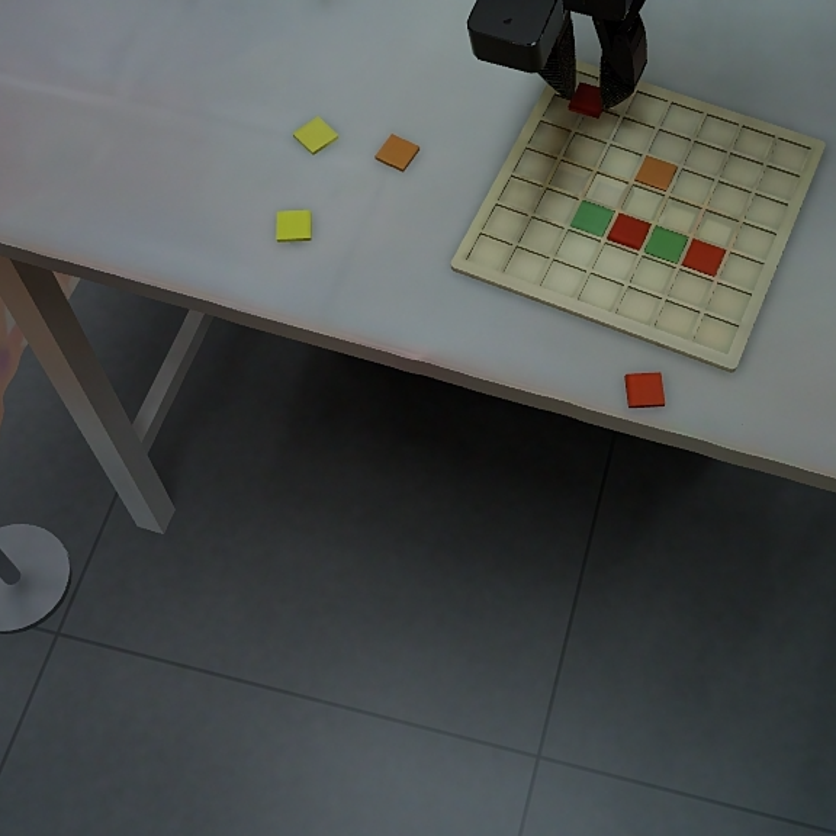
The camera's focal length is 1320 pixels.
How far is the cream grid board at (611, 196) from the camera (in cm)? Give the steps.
Physical size: about 21.8 cm
Endpoints: (507, 158), (780, 258)
Size in pixels = sqrt((780 - 507)^2 + (258 - 158)^2) = 291 px
Depth = focal length * physical size / size in pixels = 1320 * 21.8 / 291 = 98.9 cm
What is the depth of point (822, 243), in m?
0.97
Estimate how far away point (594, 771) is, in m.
1.53
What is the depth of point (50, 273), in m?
1.20
